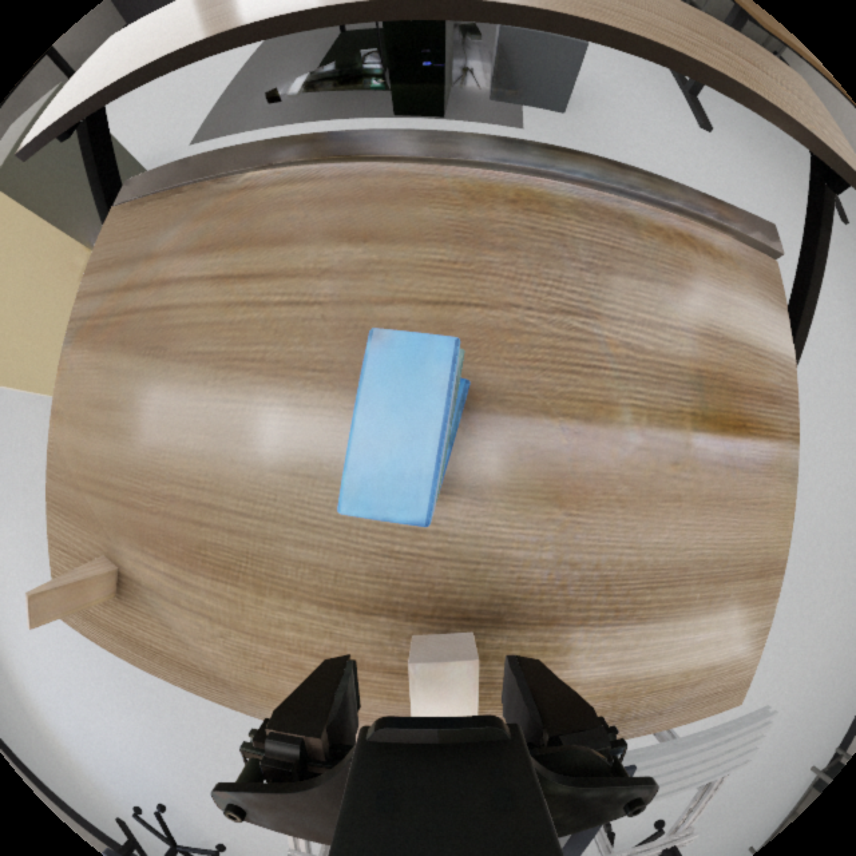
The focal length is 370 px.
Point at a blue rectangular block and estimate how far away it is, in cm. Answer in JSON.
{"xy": [408, 443], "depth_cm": 11.0}
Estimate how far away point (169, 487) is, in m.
0.200
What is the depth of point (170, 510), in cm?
19.9
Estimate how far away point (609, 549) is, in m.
0.192
